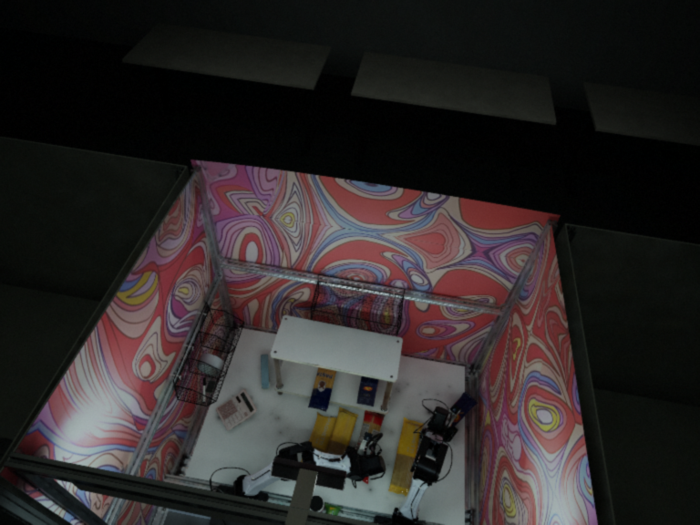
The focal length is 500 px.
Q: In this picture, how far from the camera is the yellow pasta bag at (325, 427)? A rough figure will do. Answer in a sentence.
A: Seen from the camera, the yellow pasta bag at (325, 427) lies at a depth of 2.1 m.
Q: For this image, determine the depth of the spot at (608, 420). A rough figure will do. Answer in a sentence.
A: The camera is separated from the spot at (608, 420) by 2.2 m.
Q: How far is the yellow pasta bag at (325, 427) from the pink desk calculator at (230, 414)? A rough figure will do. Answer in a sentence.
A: The segment joining the yellow pasta bag at (325, 427) and the pink desk calculator at (230, 414) has a length of 0.4 m.
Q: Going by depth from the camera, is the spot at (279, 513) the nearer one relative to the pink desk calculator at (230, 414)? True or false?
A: true
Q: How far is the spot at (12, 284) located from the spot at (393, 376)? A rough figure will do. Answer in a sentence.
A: Measured in 3D, the distance from the spot at (12, 284) to the spot at (393, 376) is 2.0 m.
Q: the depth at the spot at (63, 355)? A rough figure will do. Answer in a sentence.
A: The photo places the spot at (63, 355) at a depth of 2.2 m.
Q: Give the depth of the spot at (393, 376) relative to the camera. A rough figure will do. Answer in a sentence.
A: The spot at (393, 376) lies at roughly 1.9 m from the camera.
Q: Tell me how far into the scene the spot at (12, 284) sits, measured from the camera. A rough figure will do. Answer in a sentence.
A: The range from the camera to the spot at (12, 284) is 2.5 m.
